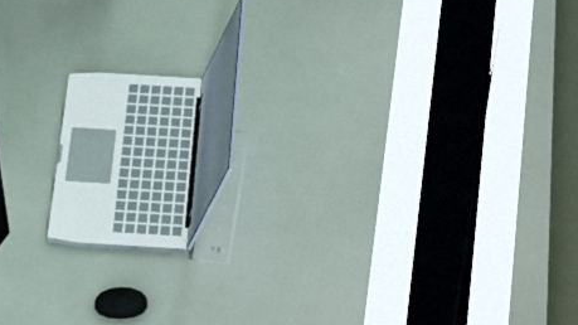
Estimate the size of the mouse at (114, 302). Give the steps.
Actual size ~ 9.0 cm
Endpoints: (94, 302), (147, 302)
Apparent size = 147 - 94 = 53 px
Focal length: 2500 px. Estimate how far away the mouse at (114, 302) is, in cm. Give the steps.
Depth = focal length * actual size / apparent size = 2500 * 9.0 / 53 = 424.5 cm
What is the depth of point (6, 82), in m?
4.590
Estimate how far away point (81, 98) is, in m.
4.548
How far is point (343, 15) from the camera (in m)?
4.710
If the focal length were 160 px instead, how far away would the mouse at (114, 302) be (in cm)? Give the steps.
Depth = focal length * actual size / apparent size = 160 * 9.0 / 53 = 27.2 cm
